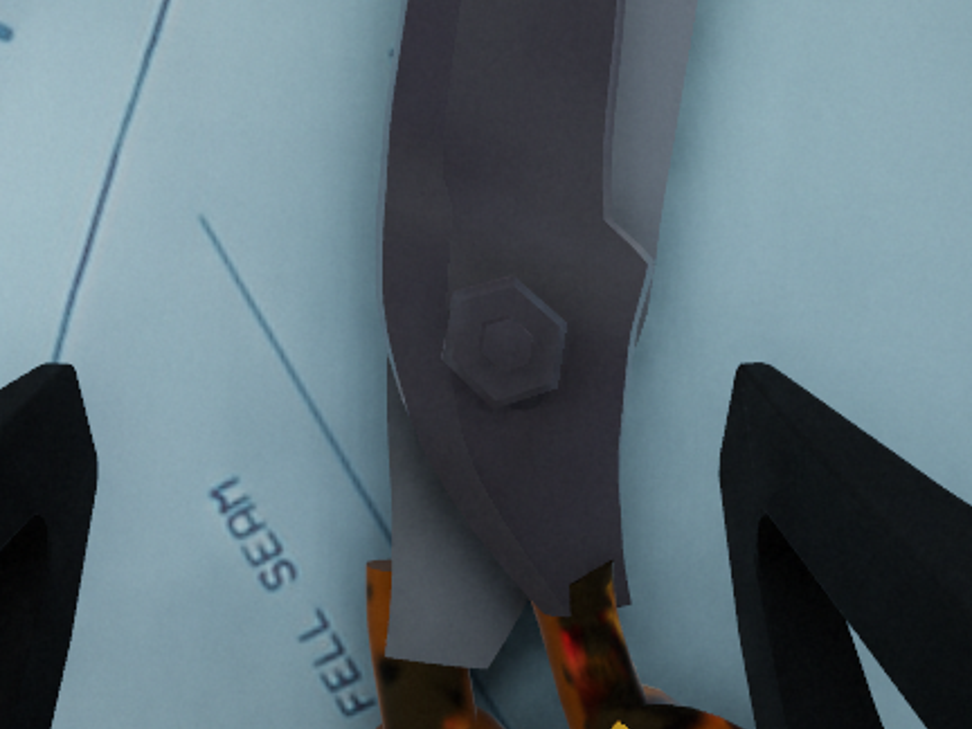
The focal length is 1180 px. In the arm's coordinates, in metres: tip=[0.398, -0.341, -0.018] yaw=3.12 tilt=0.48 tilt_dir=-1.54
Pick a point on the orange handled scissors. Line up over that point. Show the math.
Orange handled scissors: pixel (536, 16)
Going straight down, the gripper lands at: (417, 378)
Offset right in the image ≈ 0.013 m
Offset up in the image ≈ 0.039 m
Image right, in the arm's axes = (cos(yaw), sin(yaw)) = (cos(3.12), sin(3.12)) = (-1.000, 0.022)
Image up, in the arm's axes = (-sin(yaw), cos(yaw)) = (-0.022, -1.000)
Move = offset right × image right + offset up × image up = 0.013 × (-1.000, 0.022) + 0.039 × (-0.022, -1.000) = (-0.014, -0.039) m
Target = tip + move = (0.398, -0.341) + (-0.014, -0.039) = (0.384, -0.380) m
Length of the move = √((-0.014)² + (-0.039)²) = 0.041 m
Already lined up (within 0.02 m)? 0.041 ≥ 0.02, so no
